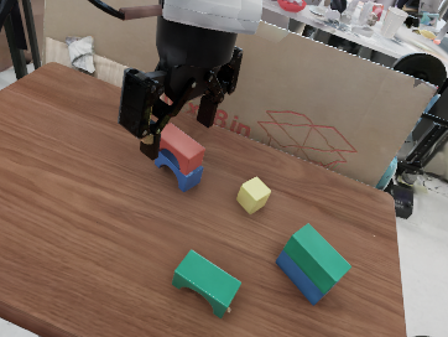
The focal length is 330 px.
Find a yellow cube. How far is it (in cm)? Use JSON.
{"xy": [254, 200], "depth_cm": 40.3}
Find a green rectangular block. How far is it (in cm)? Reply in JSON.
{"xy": [322, 268], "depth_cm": 32.3}
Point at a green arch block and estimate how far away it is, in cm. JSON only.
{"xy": [224, 285], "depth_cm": 31.6}
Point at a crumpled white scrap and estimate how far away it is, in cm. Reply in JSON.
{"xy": [77, 50], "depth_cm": 55.1}
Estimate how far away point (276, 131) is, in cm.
53.5
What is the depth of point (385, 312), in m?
0.368
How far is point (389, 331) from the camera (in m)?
0.353
